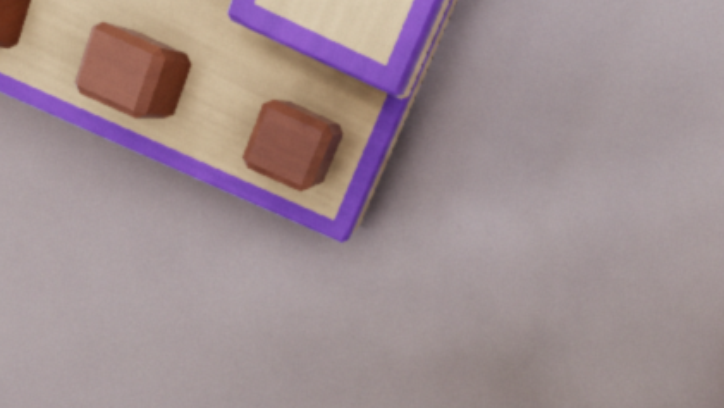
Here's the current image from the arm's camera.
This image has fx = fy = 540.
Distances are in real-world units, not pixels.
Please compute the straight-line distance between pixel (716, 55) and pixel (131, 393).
About 16.1 centimetres.
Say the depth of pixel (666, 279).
The depth is 11.7 centimetres.
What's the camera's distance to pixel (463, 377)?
Depth: 13.0 centimetres.
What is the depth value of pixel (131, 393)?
It's 14.7 centimetres away.
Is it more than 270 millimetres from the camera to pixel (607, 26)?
No.
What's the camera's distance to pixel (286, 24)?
Close to 9.3 centimetres.
